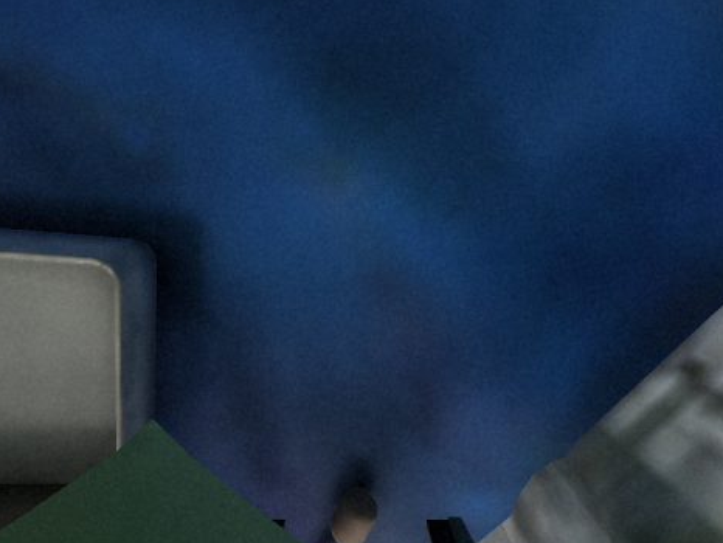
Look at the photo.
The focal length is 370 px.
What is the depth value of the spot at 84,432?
128 millimeters
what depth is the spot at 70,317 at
116 millimeters
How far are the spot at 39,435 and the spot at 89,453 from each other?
16 millimeters
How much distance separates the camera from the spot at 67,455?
130 millimeters
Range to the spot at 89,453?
131 millimeters
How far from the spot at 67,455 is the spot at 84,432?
10 millimeters
